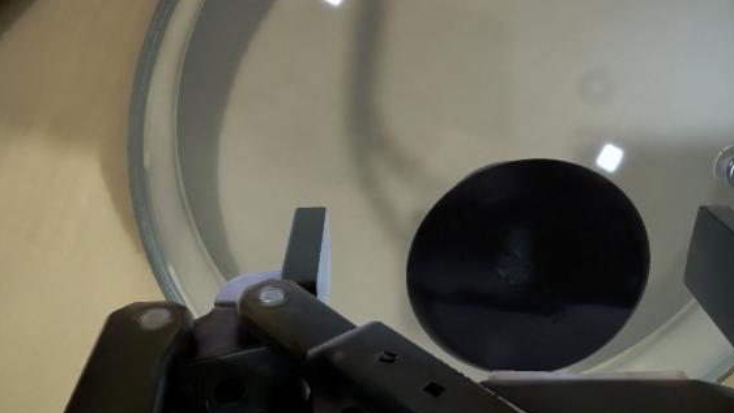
### Find the distance between the surface at 617,263 and the camera. Give it in inches.
5.6

### In this picture, how far from the camera is the surface at 479,183 (inches)?
5.5

### what is distance of the surface at 170,331 to the camera
Give it in inches.
4.1

### Distance between the surface at 434,411 and the surface at 508,273 please
Give it in inches.
2.6

